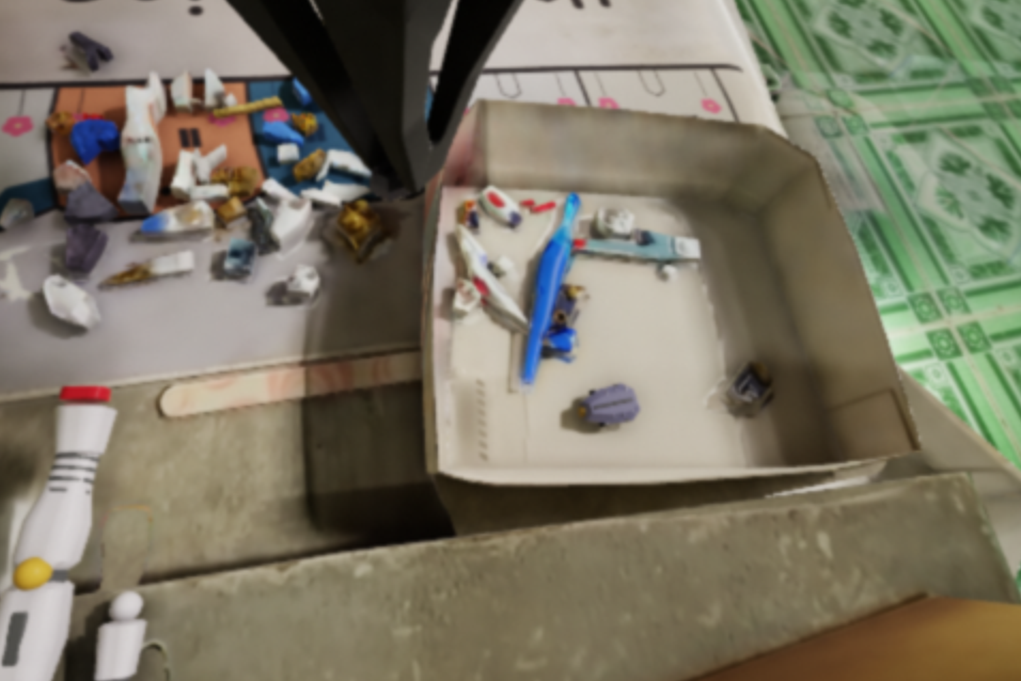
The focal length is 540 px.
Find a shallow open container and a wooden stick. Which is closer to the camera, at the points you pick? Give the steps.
Shallow open container: at (752, 276), depth ≈ 30.0 cm
Wooden stick: at (255, 387), depth ≈ 23.9 cm
Compare the depths: 23.9 < 30.0
Closer: wooden stick
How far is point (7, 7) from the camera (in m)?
0.29
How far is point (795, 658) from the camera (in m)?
0.19
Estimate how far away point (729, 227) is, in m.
0.31
